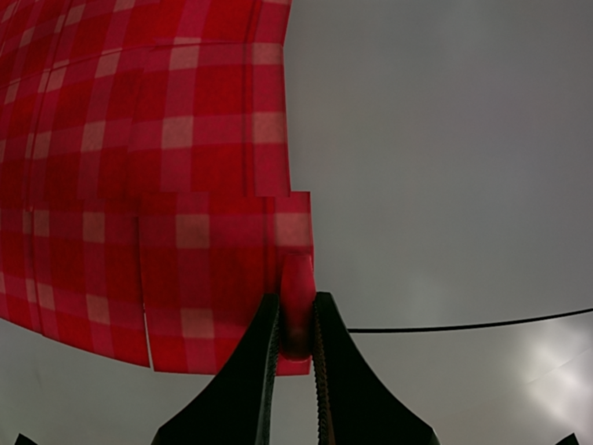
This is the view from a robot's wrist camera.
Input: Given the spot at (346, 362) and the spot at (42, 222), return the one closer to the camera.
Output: It's the spot at (346, 362).
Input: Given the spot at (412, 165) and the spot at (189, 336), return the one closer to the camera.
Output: It's the spot at (189, 336).
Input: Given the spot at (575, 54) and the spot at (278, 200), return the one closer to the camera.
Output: It's the spot at (278, 200).
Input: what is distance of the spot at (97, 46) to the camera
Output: Roughly 0.119 m from the viewpoint.
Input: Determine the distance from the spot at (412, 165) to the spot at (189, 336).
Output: I get 0.161 m.
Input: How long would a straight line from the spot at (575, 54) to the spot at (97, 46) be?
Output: Somewhere around 0.388 m.
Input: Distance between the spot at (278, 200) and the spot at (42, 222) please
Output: They're about 0.126 m apart.
